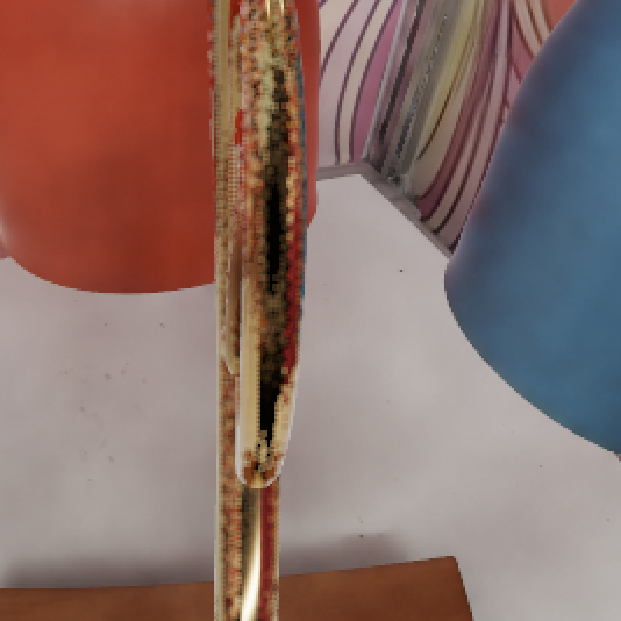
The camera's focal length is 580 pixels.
Prompt: Point (105, 489) is less than 50 cm from camera, true? Yes or no?
Response: yes

Prompt: Looking at this photo, is point (591, 182) or point (368, 243) farther from where the picture was taken?
Response: point (368, 243)

Prompt: Please verify whether the lens is less than 4 cm from point (254, 5). Yes or no?
Response: yes

Prompt: From the camera's point of view, how much farther is point (331, 398) than point (596, 296) (cm)? Number only.
Response: 24.2

Prompt: what is distance of point (552, 284) to the camera
(in cm) Number only.
Response: 10.0

